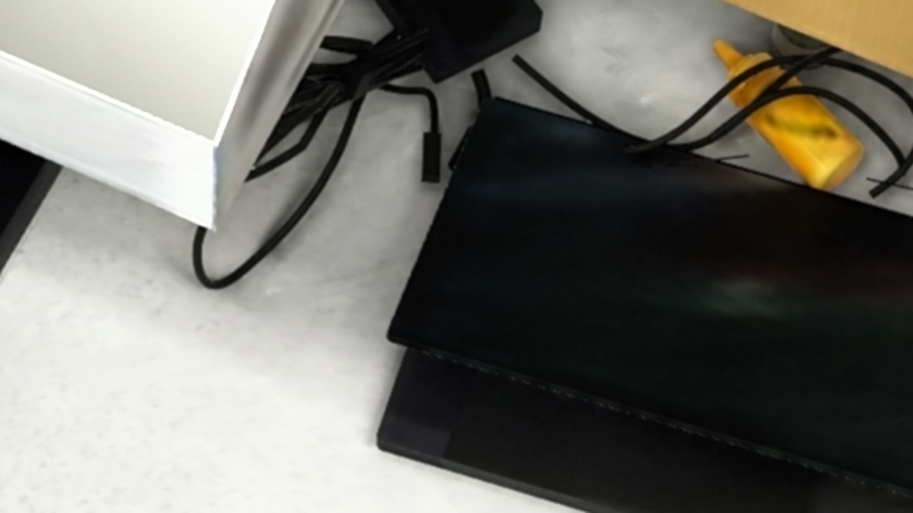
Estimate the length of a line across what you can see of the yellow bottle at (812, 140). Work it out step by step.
Physical size ≈ 6.4 cm
Edge pixels: (773, 101), (847, 176)
Size in pixels = √((847 - 773)² + (176 - 101)²) = 105 px
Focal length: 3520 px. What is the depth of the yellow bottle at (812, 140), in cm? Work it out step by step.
Distance from the camera = focal length · physical size / size in pixels = 3520 · 6.4 / 105 = 214.6 cm
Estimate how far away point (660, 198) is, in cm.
204.7
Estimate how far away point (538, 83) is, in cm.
211.9
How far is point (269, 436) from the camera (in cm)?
200.3
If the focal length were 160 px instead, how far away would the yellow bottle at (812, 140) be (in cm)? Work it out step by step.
Distance from the camera = focal length · physical size / size in pixels = 160 · 6.4 / 105 = 9.8 cm
